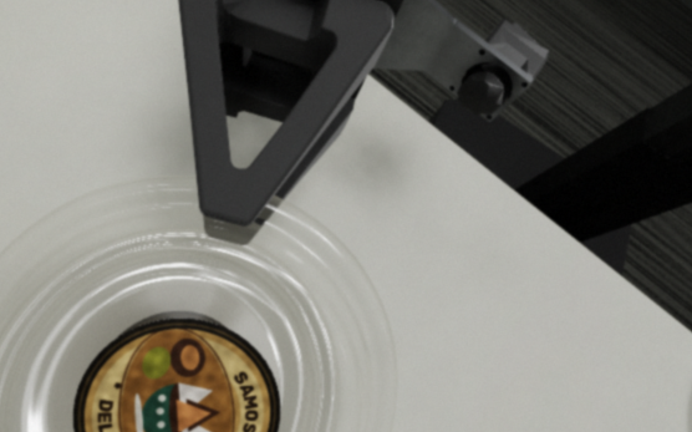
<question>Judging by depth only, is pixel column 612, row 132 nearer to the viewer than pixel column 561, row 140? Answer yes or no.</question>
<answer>Yes.</answer>
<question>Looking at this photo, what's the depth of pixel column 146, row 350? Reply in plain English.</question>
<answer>The estimated depth of pixel column 146, row 350 from the camera is 106 millimeters.</answer>
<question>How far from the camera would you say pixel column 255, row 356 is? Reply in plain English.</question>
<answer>From where the picture was taken, pixel column 255, row 356 is about 113 millimeters away.</answer>
